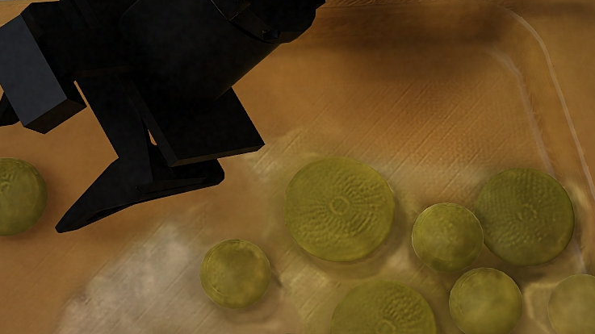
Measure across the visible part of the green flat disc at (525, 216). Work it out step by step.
Physical size ≈ 5.0 cm
Endpoints: (510, 168), (541, 264)
Size in the image = √((541 − 510)² + (264 − 168)²) = 101 px
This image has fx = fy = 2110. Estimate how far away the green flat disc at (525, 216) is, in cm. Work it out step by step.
Depth = focal length × physical size / size in the image = 2110 × 5.0 / 101 = 104.5 cm
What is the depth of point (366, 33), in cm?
105.9
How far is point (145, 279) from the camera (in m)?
1.010
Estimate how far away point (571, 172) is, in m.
1.035
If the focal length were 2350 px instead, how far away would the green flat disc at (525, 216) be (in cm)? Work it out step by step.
Depth = focal length × physical size / size in the image = 2350 × 5.0 / 101 = 116.3 cm
